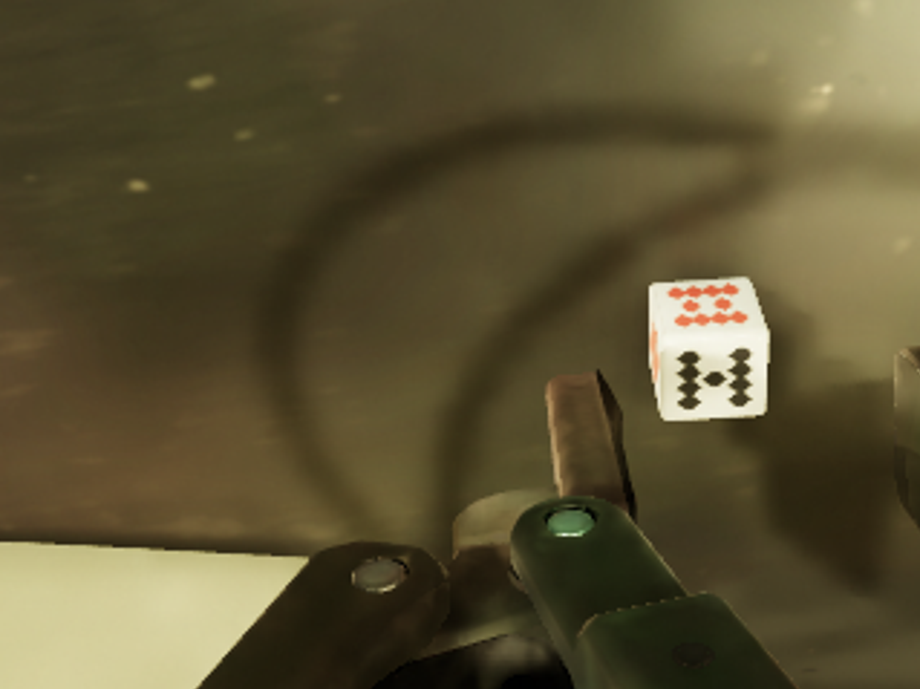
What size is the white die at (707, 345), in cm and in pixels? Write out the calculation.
Actual size ≈ 2.1 cm
Edges: (704, 280), (712, 417)
Apparent size = √((712 - 704)² + (417 - 280)²) = 137 px
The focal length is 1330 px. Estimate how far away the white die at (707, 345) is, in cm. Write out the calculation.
Distance from the camera = focal length × actual size / apparent size = 1330 × 2.1 / 137 = 20.4 cm
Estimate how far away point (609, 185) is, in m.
0.197
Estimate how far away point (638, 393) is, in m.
0.217
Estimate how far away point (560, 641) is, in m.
0.111
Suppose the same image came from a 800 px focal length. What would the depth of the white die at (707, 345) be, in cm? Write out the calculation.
Distance from the camera = focal length × actual size / apparent size = 800 × 2.1 / 137 = 12.3 cm
